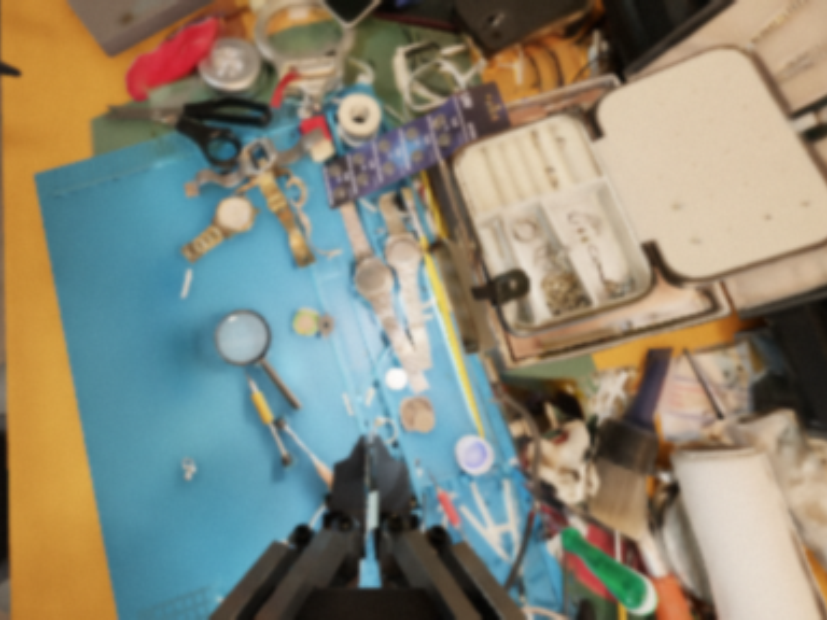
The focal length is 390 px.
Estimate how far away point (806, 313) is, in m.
0.298
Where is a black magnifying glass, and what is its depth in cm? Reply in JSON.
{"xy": [231, 332], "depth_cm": 34.7}
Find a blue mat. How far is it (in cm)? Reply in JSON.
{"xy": [227, 513], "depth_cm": 32.9}
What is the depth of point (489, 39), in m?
0.392
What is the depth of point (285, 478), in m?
0.336
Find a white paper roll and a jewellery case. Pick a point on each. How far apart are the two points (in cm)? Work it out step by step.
White paper roll: pixel (739, 534), depth: about 28.1 cm
Jewellery case: pixel (726, 132), depth: about 26.4 cm
Difference across the image: about 28.6 cm
Depth difference = 28.1 - 26.4 = 1.7 cm
Distance = sqrt(difference across the image^2 + depth difference^2) = sqrt(28.6^2 + 1.7^2) = 28.7 cm
